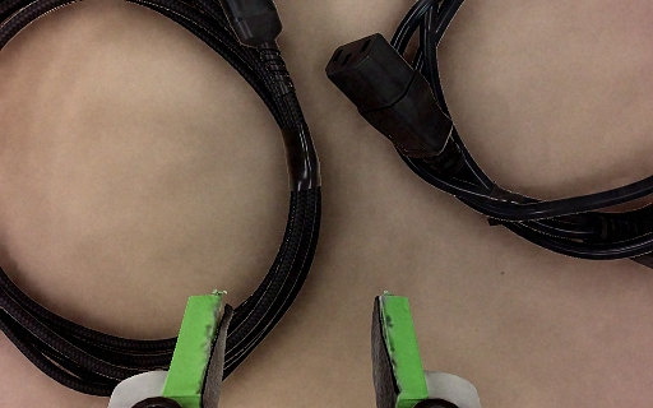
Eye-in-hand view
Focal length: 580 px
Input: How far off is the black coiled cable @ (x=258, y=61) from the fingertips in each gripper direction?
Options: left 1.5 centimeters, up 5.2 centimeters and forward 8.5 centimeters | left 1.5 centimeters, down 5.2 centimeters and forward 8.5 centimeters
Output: left 1.5 centimeters, up 5.2 centimeters and forward 8.5 centimeters
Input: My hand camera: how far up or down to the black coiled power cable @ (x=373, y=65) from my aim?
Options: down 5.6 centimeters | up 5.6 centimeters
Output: up 5.6 centimeters
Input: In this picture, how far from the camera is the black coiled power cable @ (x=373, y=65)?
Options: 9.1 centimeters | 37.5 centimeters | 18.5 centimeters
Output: 18.5 centimeters
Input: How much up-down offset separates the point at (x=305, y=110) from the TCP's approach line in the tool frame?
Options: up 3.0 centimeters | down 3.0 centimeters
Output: up 3.0 centimeters
